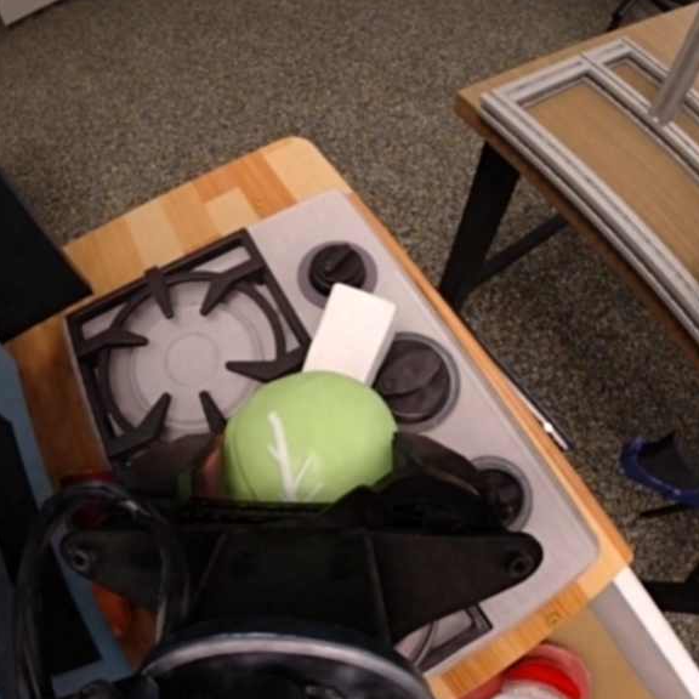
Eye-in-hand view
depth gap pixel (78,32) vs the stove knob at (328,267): 104.5 cm
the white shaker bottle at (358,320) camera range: 24.2 cm
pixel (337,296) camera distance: 24.6 cm
